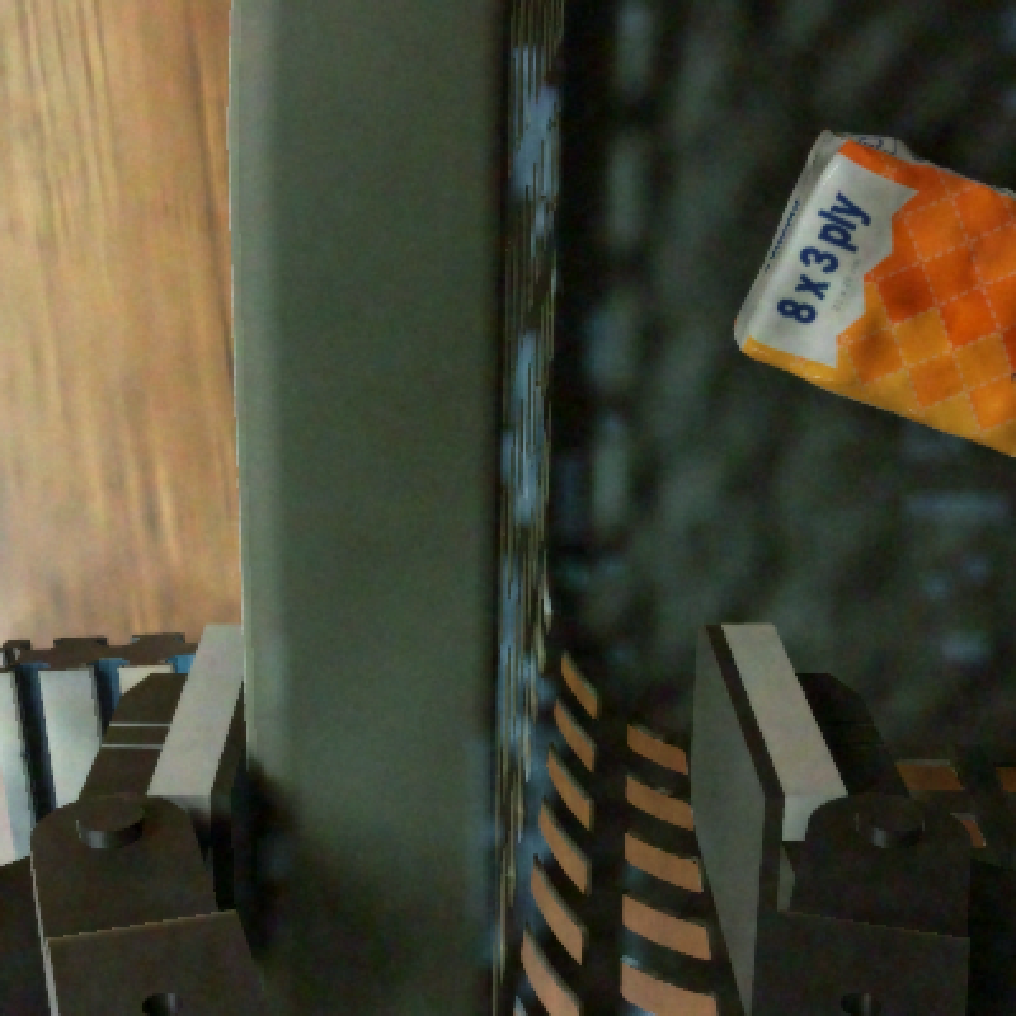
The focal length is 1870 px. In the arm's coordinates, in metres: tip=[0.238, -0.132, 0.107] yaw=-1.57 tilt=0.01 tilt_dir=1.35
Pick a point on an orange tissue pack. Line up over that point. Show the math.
Orange tissue pack: at (935, 313)
Going straight down, the gripper lands at: (485, 537)
Offset right in the picture ≈ 0.101 m
Offset up in the picture ≈ -0.019 m (measured parallel to the ground, though from here the point appears above the landing spot)
Picture right, in the arm's axes = (cos(yaw), sin(yaw)) = (cos(-1.57), sin(-1.57)) = (0.001, -1.000)
Picture up, in the arm's axes = (-sin(yaw), cos(yaw)) = (1.000, 0.001)
Move = offset right × picture right + offset up × picture up = 0.101 × (0.001, -1.000) + (-0.019) × (1.000, 0.001) = (-0.019, -0.101) m
New position = tip + move = (0.238, -0.132) + (-0.019, -0.101) = (0.219, -0.233) m
Distance to move = √((-0.019)² + (-0.101)²) = 0.103 m
Lined up to begin with (within 0.02 m)? 0.103 ≥ 0.02, so no
